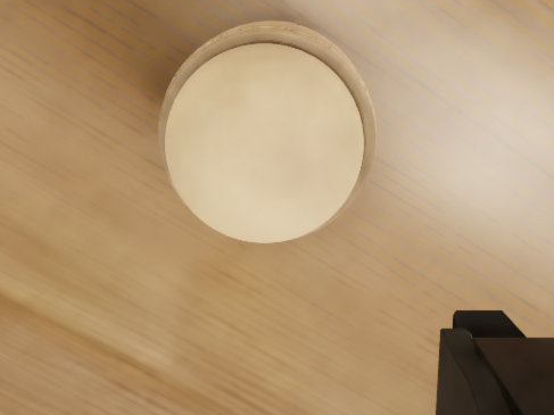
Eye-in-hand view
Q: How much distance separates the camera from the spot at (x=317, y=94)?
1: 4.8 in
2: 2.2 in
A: 1
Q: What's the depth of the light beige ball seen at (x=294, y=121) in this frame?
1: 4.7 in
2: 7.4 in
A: 1
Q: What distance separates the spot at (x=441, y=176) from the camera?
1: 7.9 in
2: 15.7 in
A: 1
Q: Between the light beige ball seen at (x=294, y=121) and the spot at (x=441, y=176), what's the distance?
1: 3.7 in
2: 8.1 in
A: 1
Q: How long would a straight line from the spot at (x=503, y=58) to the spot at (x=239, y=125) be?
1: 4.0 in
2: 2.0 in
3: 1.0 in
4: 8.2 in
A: 1
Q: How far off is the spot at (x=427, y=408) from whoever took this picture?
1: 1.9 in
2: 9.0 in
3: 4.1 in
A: 2
